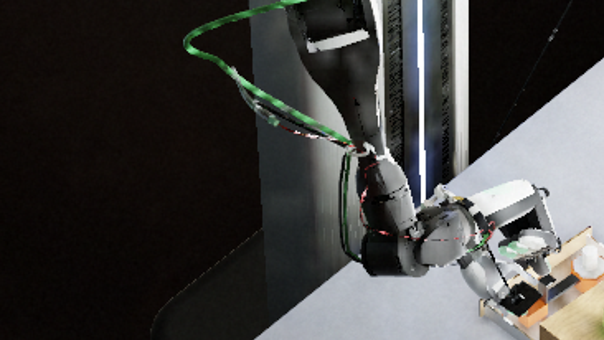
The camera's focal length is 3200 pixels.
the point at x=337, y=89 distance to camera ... 3.46 m
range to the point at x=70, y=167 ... 5.12 m
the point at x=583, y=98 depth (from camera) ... 4.08 m
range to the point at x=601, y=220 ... 3.91 m
